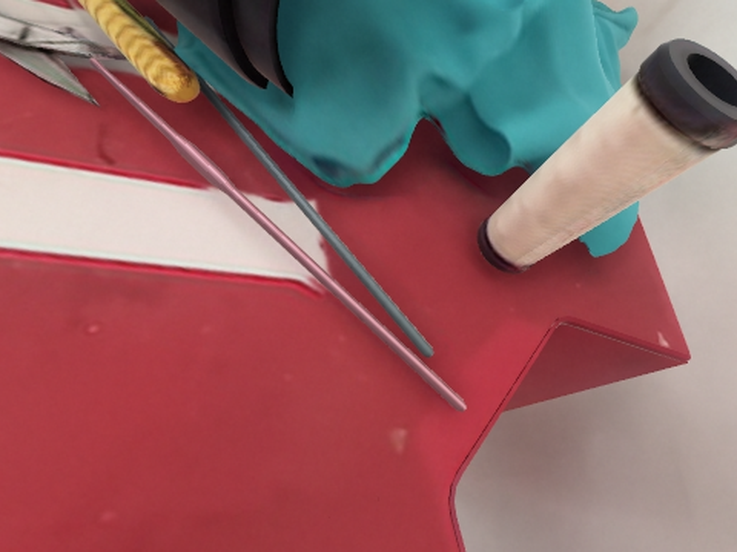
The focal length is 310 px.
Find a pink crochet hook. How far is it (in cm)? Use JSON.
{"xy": [294, 249], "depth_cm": 7.8}
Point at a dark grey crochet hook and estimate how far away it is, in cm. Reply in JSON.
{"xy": [266, 161], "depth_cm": 8.6}
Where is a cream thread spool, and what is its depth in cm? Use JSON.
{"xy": [684, 88], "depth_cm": 4.7}
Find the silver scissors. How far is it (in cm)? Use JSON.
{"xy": [17, 45], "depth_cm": 7.9}
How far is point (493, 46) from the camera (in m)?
0.087
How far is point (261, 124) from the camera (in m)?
0.087
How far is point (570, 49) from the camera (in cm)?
10.4
